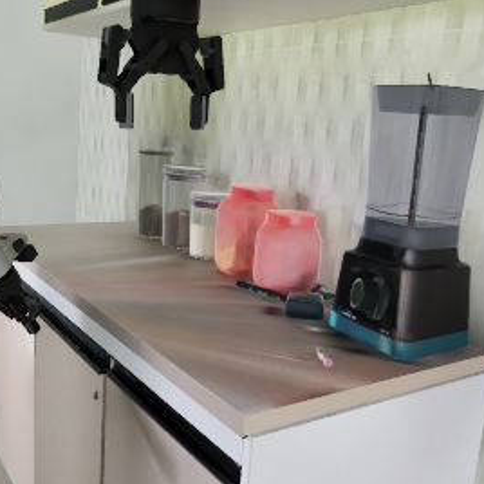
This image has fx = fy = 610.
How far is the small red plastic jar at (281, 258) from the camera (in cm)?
119.2
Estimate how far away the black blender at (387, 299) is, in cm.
92.2
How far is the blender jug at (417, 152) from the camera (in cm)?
87.6
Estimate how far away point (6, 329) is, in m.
1.672
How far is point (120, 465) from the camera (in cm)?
106.0
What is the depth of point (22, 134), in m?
2.220
